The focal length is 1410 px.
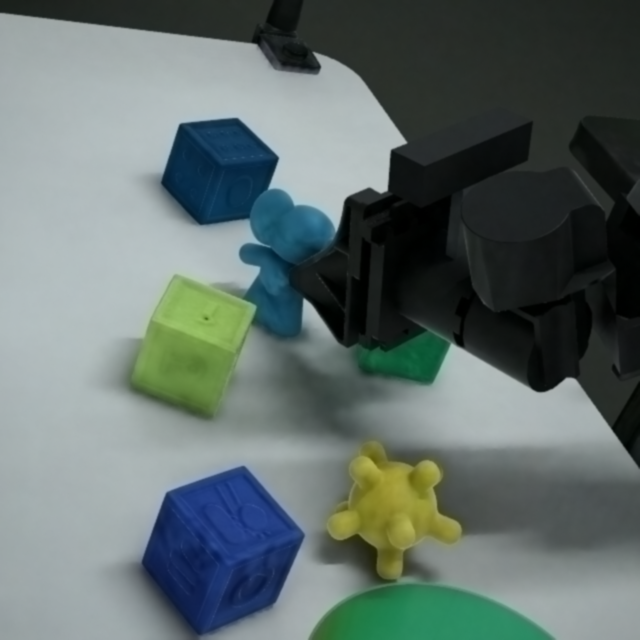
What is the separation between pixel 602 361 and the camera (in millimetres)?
2479

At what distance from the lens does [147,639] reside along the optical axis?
2.305 feet

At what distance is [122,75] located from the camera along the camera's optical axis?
1156mm

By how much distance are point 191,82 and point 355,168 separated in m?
0.158

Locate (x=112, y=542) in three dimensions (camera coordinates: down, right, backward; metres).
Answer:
(0.117, -0.110, -0.746)

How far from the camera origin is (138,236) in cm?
98.0

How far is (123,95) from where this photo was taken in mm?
1131

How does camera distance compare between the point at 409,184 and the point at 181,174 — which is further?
the point at 181,174

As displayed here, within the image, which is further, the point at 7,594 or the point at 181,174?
the point at 181,174

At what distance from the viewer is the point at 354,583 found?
0.780 metres

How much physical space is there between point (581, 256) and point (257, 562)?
0.763 feet

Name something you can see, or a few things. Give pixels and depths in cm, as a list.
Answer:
- yellow green block [202, 354]: 82.7 cm
- yellow spiky toy [382, 495]: 77.1 cm
- dark blue block [205, 184]: 100.3 cm

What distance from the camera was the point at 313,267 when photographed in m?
0.891

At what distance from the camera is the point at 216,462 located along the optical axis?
0.822 meters

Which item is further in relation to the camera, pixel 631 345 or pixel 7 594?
pixel 631 345

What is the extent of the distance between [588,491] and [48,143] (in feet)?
1.511

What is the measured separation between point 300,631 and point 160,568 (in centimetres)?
8.1

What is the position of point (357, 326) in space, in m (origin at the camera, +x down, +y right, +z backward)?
(0.004, 0.023, -0.860)
